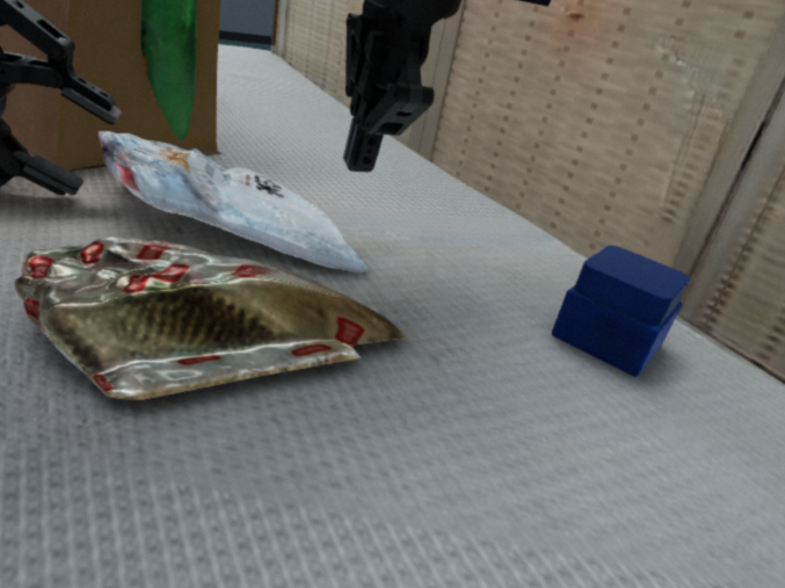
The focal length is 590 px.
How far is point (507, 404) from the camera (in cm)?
33.9
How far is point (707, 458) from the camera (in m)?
0.328
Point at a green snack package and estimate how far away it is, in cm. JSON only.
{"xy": [171, 7], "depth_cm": 53.2}
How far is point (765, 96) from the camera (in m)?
0.545
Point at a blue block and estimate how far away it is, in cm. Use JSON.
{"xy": [637, 309], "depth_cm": 37.2}
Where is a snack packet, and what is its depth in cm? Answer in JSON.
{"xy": [193, 195], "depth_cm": 41.9}
